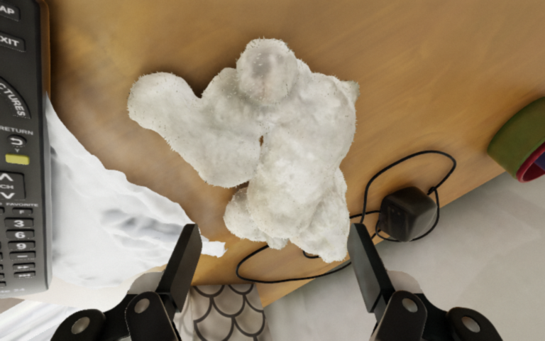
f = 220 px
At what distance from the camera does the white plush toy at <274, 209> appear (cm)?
13.9
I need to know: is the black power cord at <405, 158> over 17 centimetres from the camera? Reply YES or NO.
YES
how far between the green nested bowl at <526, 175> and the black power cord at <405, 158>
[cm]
23.0
